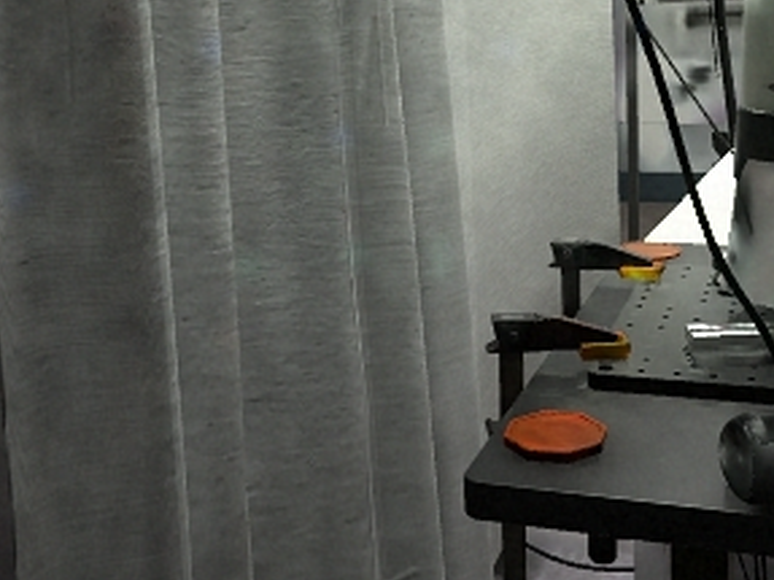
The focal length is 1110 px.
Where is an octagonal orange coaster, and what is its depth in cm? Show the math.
Position in the image: (543, 432)
Endpoints: (504, 432), (603, 441)
Size in the image = sqrt((603 - 504)**2 + (441 - 432)**2) = 99 px
Real size ~ 6.4 cm
Distance from the camera = focal length * real size / size in the image = 1110 * 6.4 / 99 = 71.8 cm
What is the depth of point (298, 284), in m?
1.299
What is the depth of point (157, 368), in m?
0.928
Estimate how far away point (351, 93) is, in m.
1.272
